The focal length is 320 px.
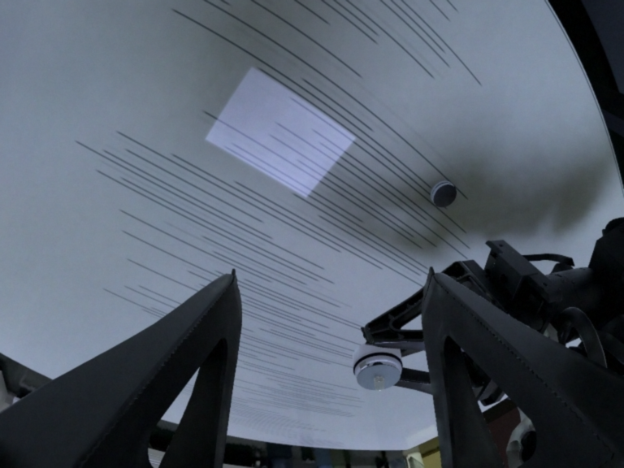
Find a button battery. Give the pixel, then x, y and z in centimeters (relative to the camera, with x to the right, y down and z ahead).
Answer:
(441,192), at (9.4, -3.0, 21.9)

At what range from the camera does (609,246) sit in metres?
0.17

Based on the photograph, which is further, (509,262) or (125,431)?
(509,262)

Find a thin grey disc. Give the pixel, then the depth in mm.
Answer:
[373, 377], 155 mm

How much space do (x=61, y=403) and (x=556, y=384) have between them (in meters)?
0.07

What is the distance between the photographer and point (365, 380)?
0.16 meters

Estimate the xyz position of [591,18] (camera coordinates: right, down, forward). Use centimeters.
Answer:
(69.2, -53.4, 44.9)

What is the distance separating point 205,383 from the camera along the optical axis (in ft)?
0.24

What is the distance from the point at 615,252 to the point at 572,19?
80.2 cm

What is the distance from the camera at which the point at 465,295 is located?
6.9 centimetres

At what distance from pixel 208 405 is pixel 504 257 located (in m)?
0.17

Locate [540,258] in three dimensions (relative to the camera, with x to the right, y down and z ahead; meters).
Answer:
(0.206, 0.022, 0.239)

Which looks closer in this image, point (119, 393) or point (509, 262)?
point (119, 393)

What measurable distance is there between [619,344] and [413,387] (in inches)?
5.48

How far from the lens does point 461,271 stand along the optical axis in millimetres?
184

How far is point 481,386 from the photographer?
16.1cm

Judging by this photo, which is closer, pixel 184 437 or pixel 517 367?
pixel 517 367

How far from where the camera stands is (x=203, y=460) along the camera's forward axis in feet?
0.20

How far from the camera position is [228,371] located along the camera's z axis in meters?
0.08
